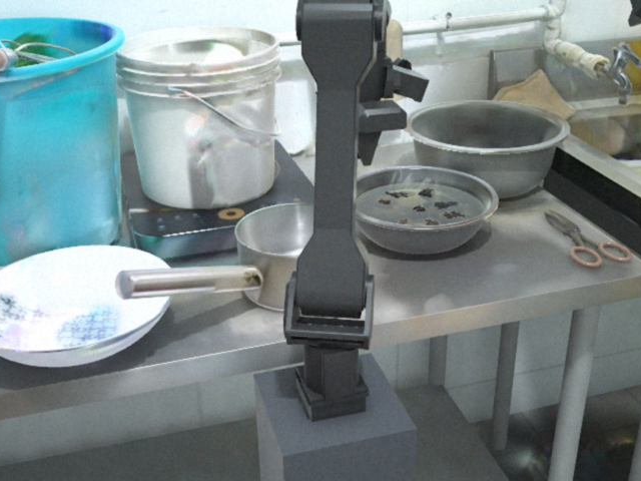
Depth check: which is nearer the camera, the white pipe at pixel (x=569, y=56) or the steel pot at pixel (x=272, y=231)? steel pot
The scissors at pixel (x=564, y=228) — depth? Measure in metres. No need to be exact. 1.2
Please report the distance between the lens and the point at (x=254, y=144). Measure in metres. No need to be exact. 1.2
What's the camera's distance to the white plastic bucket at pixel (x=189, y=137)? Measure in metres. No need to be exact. 1.1
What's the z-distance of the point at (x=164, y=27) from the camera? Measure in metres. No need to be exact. 1.3
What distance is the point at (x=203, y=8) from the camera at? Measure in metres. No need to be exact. 1.3
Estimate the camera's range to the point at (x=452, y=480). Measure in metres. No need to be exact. 1.5
